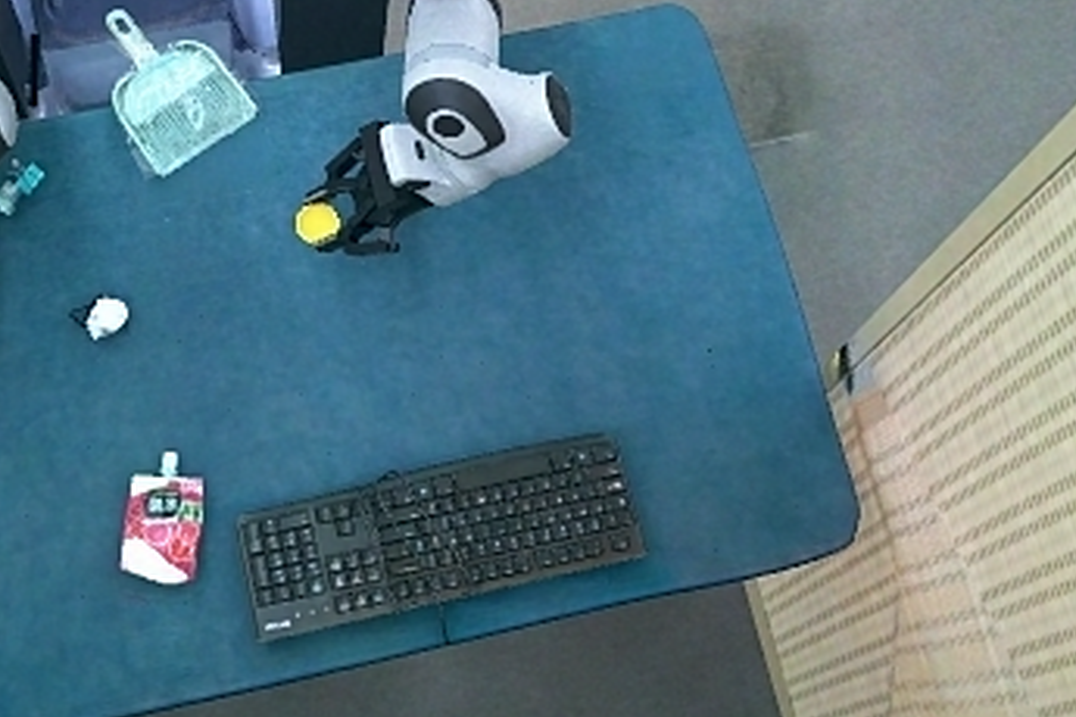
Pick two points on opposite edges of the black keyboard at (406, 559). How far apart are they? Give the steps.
Physical span: about 43.8 cm
Opposite edges: (249, 591), (635, 514)
Span in pixels = sqrt((635 - 249)^2 + (591 - 514)^2) = 394 px
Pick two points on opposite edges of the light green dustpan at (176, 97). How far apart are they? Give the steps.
Physical span: about 19.9 cm
Opposite edges: (121, 9), (207, 146)
Span in pixels = sqrt((207 - 121)^2 + (146 - 9)^2) = 162 px
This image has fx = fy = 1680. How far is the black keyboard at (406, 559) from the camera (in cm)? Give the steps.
Depth = focal length * physical span / span in pixels = 1680 * 43.8 / 394 = 186.8 cm
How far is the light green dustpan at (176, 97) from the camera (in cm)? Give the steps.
Depth = focal length * physical span / span in pixels = 1680 * 19.9 / 162 = 206.4 cm
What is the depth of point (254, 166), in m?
2.01
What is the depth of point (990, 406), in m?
1.65
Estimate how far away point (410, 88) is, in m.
1.67
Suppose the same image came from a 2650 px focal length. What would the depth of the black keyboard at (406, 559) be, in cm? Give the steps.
Depth = focal length * physical span / span in pixels = 2650 * 43.8 / 394 = 294.6 cm
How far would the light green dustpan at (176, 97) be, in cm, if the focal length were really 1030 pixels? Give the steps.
Depth = focal length * physical span / span in pixels = 1030 * 19.9 / 162 = 126.5 cm
